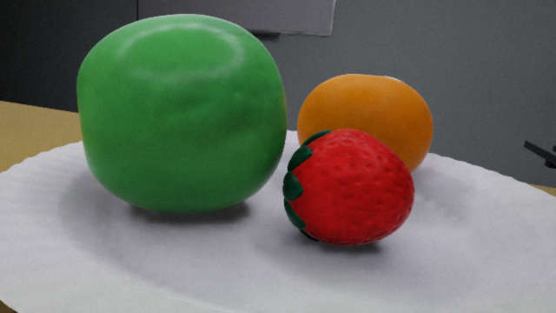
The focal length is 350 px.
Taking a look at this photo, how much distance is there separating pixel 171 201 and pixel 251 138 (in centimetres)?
3.5

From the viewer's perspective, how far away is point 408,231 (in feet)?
0.48

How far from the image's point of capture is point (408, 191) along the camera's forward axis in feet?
0.37

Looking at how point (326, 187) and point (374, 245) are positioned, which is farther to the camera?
point (374, 245)

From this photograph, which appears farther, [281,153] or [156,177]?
[281,153]

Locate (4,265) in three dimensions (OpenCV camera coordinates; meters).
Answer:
(-0.059, 0.024, 0.077)

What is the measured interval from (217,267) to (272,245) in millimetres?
24

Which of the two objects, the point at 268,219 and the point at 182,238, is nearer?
the point at 182,238

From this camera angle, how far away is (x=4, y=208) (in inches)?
4.15

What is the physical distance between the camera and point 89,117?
0.11 m

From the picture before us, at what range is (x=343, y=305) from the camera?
3.77 inches

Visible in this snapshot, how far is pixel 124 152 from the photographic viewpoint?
0.11 metres

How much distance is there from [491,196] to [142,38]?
0.16 meters

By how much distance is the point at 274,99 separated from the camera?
122 millimetres

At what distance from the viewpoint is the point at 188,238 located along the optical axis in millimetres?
124

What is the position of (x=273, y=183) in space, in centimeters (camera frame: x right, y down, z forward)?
(-0.3, 1.5, 19.6)

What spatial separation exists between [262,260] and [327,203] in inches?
1.11

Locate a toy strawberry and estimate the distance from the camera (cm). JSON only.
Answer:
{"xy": [340, 178], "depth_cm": 10.9}
